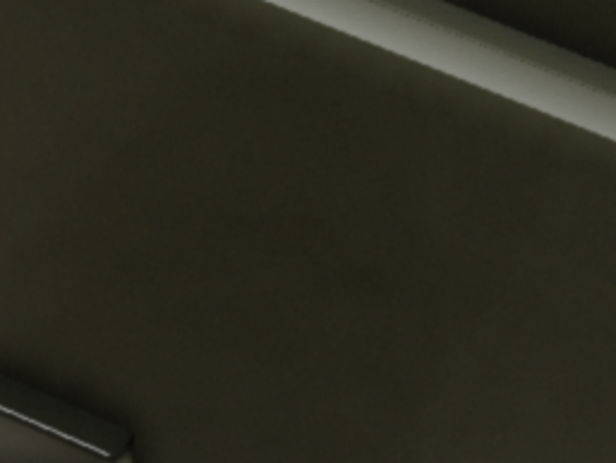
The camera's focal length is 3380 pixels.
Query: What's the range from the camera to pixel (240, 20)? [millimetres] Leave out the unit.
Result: 860
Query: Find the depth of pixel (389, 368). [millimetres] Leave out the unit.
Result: 930
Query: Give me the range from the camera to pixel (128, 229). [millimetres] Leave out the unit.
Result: 936
